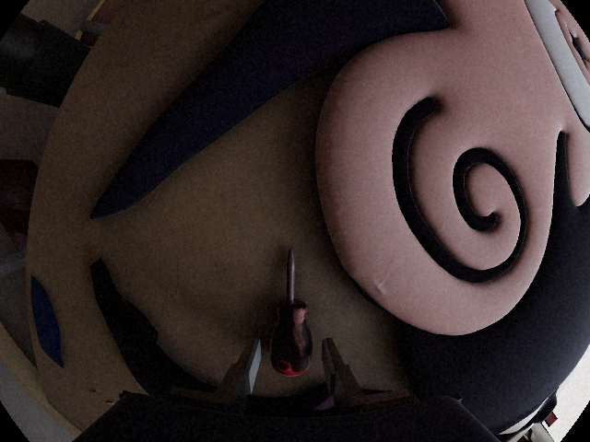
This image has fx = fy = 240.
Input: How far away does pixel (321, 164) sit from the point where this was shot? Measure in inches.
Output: 5.7
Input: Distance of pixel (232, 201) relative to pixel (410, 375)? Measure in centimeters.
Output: 22.0
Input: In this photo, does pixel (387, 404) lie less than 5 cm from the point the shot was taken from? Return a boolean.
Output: False
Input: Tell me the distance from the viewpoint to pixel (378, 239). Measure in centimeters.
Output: 14.6
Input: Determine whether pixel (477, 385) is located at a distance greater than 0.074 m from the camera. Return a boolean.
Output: True
